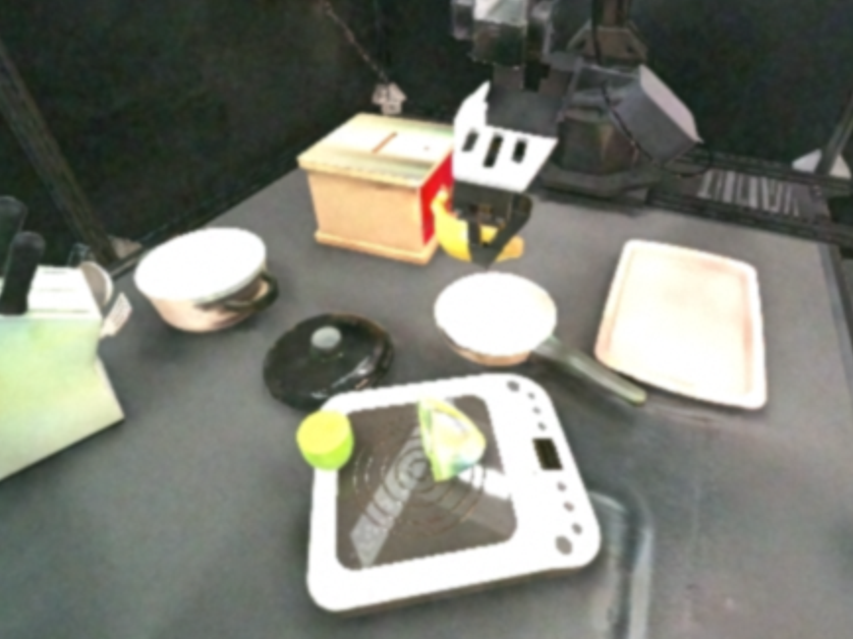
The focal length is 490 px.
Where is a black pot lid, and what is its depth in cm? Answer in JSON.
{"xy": [331, 354], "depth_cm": 42.7}
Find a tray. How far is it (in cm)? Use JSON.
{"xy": [700, 352], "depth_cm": 46.2}
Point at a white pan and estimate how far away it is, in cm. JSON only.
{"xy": [478, 333], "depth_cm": 47.8}
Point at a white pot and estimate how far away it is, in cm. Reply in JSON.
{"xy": [213, 278], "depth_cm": 53.7}
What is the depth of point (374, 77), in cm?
92.5
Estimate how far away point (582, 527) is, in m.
0.311
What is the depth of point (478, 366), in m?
0.449
